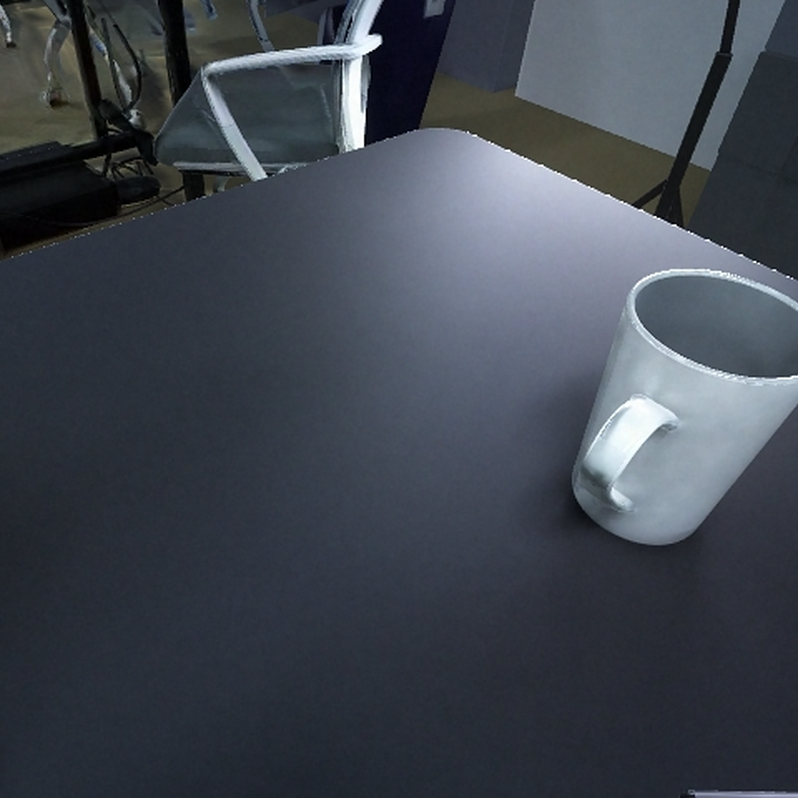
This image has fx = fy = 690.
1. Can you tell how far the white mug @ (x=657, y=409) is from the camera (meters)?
It's 0.298 m away.
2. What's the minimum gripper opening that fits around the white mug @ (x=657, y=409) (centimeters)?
Just about 8.1 cm.
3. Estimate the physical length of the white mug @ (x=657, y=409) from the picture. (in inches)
That's around 5.5 in.
